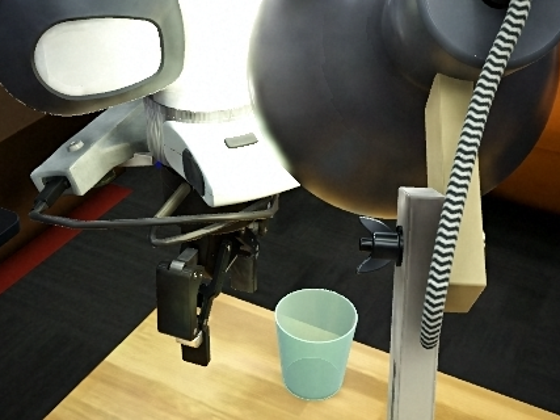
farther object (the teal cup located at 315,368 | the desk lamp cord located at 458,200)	The teal cup
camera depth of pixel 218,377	79 centimetres
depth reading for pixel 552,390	177 centimetres
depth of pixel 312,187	39 centimetres
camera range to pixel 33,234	219 centimetres
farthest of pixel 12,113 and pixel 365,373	Pixel 12,113
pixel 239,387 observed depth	78 centimetres
